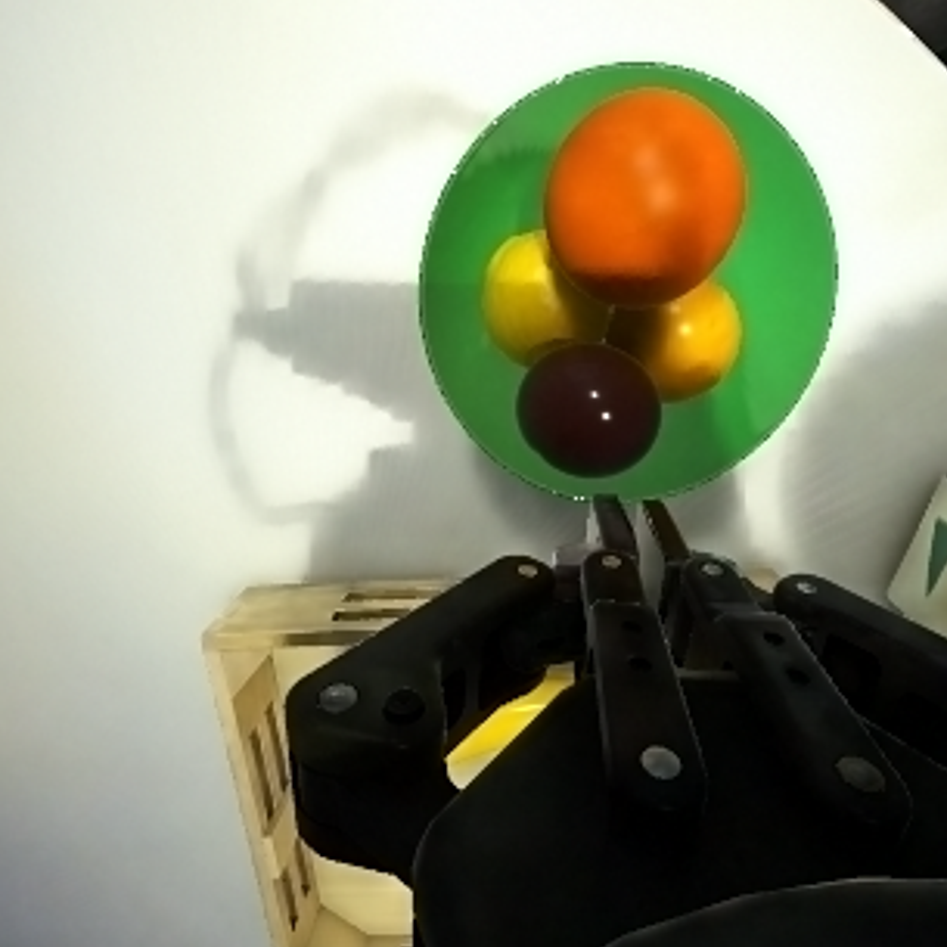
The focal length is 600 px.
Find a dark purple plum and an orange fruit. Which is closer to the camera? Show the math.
Dark purple plum: pixel (591, 414), depth ≈ 22.4 cm
Orange fruit: pixel (669, 225), depth ≈ 19.0 cm
Compare the depths: 19.0 < 22.4
Answer: orange fruit
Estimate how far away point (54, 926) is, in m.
0.430
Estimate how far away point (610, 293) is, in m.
0.214
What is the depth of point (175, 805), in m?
0.396
